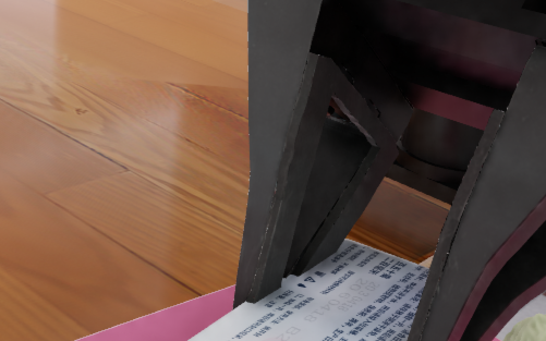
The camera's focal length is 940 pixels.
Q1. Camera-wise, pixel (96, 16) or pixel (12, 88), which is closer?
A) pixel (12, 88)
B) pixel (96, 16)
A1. A)

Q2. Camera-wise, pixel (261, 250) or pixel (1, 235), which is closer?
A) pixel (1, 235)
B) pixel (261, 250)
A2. B)

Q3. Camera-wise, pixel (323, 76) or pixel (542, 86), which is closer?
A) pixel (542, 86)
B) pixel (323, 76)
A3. A)

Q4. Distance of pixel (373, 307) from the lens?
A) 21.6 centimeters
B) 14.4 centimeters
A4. A)

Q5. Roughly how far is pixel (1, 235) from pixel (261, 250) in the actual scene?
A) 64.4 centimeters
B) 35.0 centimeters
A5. B)

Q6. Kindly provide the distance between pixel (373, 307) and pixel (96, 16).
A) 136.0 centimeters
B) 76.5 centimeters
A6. B)

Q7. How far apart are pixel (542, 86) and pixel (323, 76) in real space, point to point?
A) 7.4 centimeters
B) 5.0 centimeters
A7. B)

